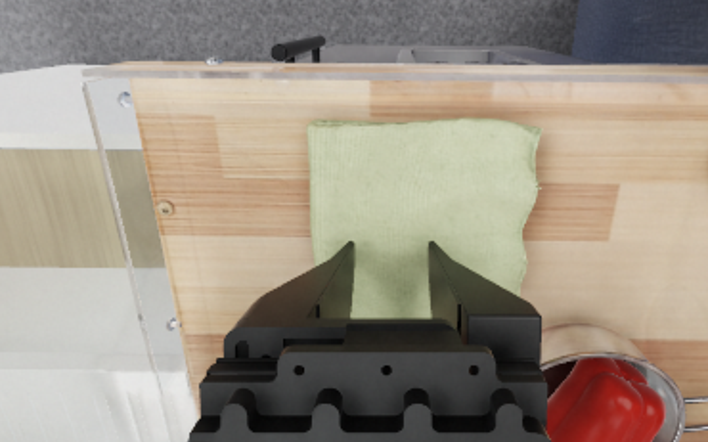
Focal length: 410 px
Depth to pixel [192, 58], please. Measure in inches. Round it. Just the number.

30

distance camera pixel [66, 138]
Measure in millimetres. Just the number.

327

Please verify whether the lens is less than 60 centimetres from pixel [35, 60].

no

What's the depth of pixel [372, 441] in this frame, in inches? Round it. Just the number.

4

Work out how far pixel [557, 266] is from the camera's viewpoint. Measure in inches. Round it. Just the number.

8

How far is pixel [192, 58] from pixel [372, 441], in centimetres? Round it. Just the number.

81

